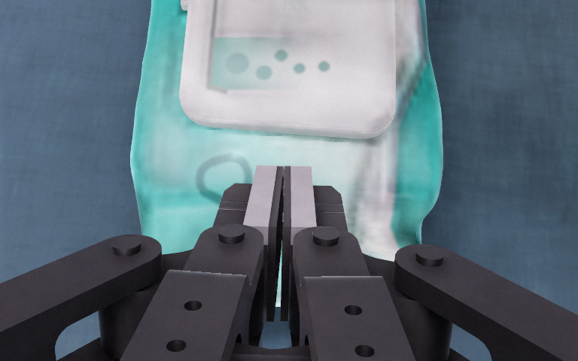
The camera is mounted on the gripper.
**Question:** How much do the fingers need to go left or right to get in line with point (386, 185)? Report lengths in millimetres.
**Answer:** 30 millimetres to the right

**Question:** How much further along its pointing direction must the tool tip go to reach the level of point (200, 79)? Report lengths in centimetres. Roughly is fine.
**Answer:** 5 centimetres

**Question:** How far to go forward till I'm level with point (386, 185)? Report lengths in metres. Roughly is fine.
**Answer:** 0.03 metres

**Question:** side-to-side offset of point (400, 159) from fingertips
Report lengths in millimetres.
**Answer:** 35 millimetres to the right

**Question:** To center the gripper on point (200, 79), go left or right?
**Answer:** left

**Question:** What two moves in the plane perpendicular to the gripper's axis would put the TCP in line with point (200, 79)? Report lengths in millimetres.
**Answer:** 26 millimetres to the left, 22 millimetres up

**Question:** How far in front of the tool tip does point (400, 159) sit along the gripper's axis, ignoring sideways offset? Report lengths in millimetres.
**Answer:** 38 millimetres

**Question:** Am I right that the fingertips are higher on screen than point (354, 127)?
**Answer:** no

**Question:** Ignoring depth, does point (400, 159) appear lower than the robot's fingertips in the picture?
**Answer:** no

